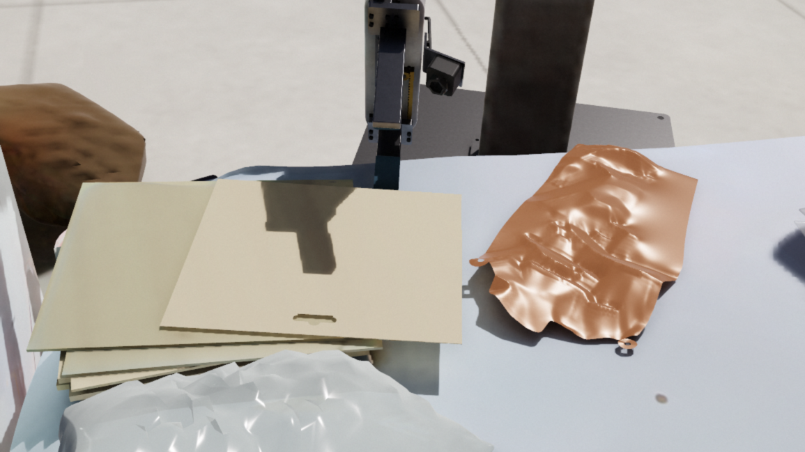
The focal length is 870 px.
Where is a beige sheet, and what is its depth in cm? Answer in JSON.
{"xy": [378, 283], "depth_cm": 59.2}
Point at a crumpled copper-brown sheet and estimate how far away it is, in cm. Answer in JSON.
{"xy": [599, 285], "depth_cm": 63.6}
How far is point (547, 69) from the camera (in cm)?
129.5
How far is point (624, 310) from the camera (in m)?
0.618
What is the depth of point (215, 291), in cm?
57.5
